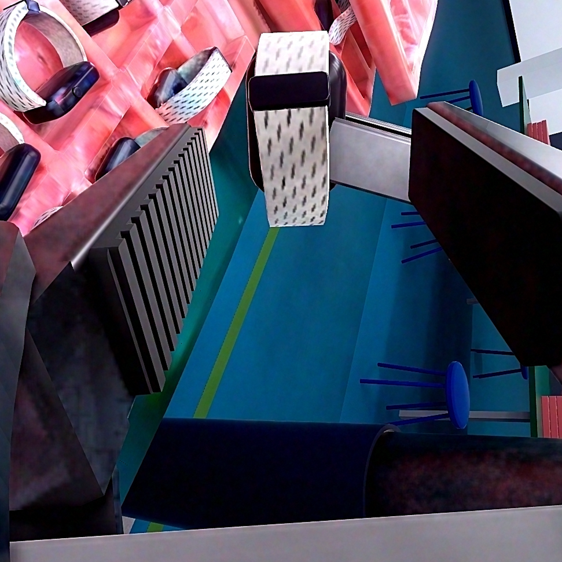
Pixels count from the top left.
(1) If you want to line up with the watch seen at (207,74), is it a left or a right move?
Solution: left
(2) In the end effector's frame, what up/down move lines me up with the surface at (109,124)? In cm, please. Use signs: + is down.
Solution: 3.7
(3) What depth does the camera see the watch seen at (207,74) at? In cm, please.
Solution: 36.8
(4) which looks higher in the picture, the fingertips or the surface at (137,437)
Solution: the fingertips
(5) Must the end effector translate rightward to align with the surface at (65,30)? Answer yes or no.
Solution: no
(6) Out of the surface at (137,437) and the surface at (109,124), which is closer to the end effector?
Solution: surface at (109,124)
